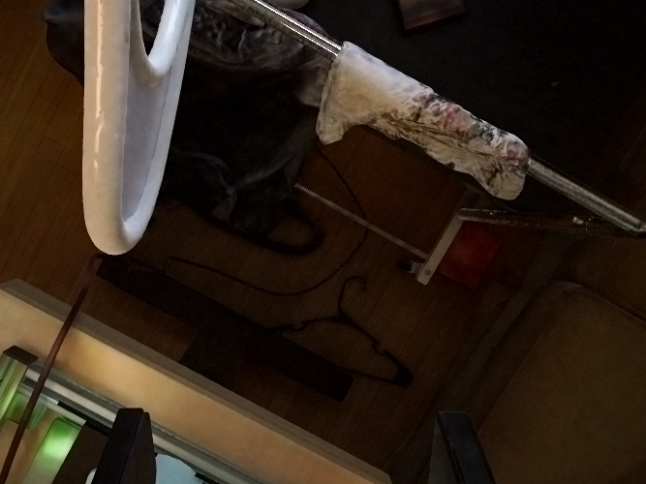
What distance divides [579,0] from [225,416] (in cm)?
89.9

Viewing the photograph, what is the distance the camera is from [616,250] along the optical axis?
3.798 ft

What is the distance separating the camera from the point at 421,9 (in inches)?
42.60

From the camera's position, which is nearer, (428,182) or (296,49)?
(296,49)

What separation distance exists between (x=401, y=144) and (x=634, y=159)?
45.8cm

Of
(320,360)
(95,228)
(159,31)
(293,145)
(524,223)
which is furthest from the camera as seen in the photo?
(320,360)

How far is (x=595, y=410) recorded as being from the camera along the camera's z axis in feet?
3.866

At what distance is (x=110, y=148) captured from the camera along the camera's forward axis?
0.344 ft

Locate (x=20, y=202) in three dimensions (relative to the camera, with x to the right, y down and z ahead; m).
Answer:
(-0.739, -0.096, 1.527)

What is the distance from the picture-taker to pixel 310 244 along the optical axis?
1.565m

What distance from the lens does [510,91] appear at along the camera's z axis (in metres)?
1.121

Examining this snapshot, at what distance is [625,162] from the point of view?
49.04 inches

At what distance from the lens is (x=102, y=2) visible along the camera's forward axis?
0.093 meters

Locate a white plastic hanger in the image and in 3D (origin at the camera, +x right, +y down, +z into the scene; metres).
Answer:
(125,96), at (-0.032, -0.024, 0.103)

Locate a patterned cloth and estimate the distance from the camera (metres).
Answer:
(351, 99), 0.750 metres

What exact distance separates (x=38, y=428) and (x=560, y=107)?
97.5 centimetres

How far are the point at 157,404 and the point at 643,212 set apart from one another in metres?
0.882

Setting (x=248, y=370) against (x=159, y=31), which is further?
(x=248, y=370)

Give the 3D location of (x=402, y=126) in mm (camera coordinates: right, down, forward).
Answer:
(98, -144, 807)
